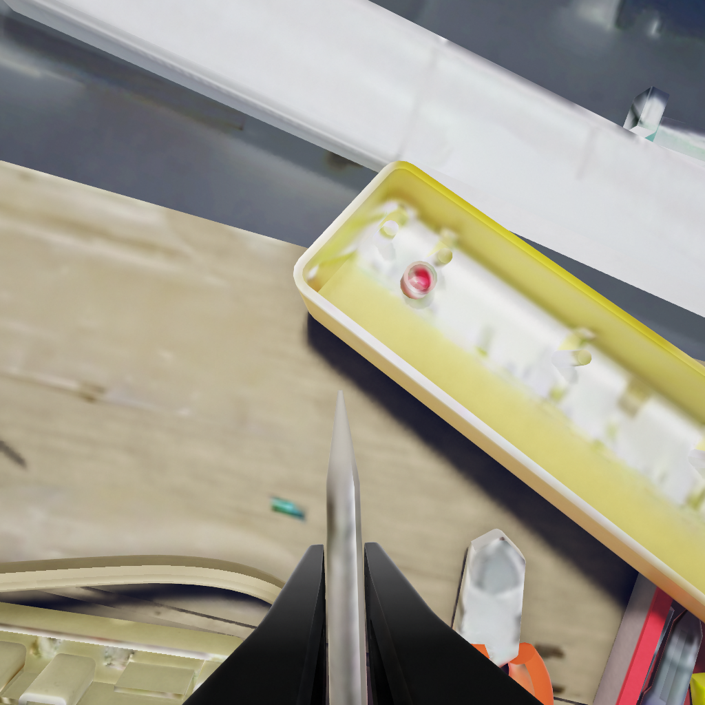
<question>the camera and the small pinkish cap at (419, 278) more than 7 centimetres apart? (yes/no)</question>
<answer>yes</answer>
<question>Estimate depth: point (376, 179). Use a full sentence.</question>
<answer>The distance from the camera to point (376, 179) is 14.5 centimetres.</answer>
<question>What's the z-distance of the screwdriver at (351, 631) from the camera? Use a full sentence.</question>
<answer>The depth of the screwdriver at (351, 631) is 9.8 centimetres.</answer>
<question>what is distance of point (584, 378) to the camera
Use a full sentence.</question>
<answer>Point (584, 378) appears at a camera distance of 16.8 centimetres.</answer>
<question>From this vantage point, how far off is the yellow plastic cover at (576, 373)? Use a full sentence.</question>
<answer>The yellow plastic cover at (576, 373) is at a depth of 16.8 centimetres.</answer>
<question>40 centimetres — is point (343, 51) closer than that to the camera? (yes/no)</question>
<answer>yes</answer>
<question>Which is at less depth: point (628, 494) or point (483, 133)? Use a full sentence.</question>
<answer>Of point (628, 494) and point (483, 133), the camera is closer to point (628, 494).</answer>
